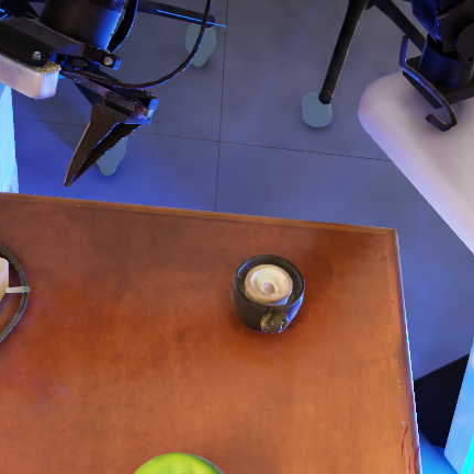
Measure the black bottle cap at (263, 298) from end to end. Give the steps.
Real size ≈ 6.9 cm
Edge pixels: (254, 330), (278, 255)
Size in pixels = √((278 - 254)² + (330 - 255)²) = 79 px
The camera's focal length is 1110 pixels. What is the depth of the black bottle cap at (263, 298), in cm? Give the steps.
Distance = focal length × real size / size in pixels = 1110 × 6.9 / 79 = 96.9 cm
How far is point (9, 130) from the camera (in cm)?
117.4
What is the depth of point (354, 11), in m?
2.366
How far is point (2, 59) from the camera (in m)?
0.803
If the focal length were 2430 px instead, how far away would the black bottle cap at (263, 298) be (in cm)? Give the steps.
Distance = focal length × real size / size in pixels = 2430 × 6.9 / 79 = 212.2 cm
